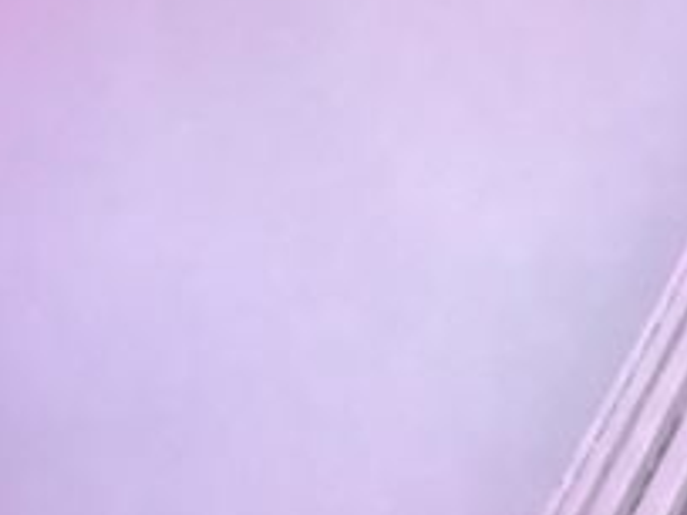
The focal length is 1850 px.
1. Estimate the real-world distance between the spot at x=540, y=220 and the spot at x=65, y=422. (Unit: millimetres)
75mm
2. What is the depth value of the spot at x=65, y=422? (Unit: millimetres)
270mm
3. i need the depth for the spot at x=163, y=196
(Unit: millimetres)
277mm
4. How far off is the spot at x=584, y=149 from whoever took this picture? (Unit: millimetres)
249mm
